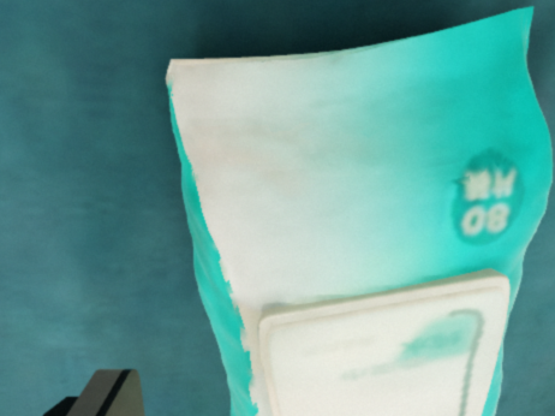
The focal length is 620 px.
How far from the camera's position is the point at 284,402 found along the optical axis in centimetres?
16.9

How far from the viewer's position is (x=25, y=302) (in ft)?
0.68

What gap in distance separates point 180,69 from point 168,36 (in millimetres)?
28

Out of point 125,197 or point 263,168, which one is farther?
point 125,197

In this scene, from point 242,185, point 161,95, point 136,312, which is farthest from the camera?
point 136,312

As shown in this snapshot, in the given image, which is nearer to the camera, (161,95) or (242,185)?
(242,185)

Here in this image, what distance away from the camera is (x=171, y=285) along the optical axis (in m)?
0.21

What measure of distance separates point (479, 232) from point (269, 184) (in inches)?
2.17

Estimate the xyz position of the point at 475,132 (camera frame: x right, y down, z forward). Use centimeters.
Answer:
(4.8, -1.8, 14.6)

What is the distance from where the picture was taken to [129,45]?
0.16 meters

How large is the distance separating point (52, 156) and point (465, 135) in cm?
10.9

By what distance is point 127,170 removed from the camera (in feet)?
0.59

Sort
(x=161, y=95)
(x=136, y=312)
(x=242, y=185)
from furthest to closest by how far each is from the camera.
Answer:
(x=136, y=312) → (x=161, y=95) → (x=242, y=185)

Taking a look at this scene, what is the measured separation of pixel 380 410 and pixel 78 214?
0.10 meters

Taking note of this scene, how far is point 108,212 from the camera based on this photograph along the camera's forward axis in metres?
0.19

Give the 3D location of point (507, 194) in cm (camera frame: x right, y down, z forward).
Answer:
(5.7, -0.3, 14.8)

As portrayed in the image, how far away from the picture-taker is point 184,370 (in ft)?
0.79

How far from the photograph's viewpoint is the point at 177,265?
20.6cm

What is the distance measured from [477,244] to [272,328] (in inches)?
2.18

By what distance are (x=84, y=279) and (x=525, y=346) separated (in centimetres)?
18.7

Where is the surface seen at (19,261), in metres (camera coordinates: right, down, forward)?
(-0.076, 0.016, 0.196)

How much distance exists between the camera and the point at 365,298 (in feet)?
0.50

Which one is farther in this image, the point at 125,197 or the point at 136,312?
the point at 136,312
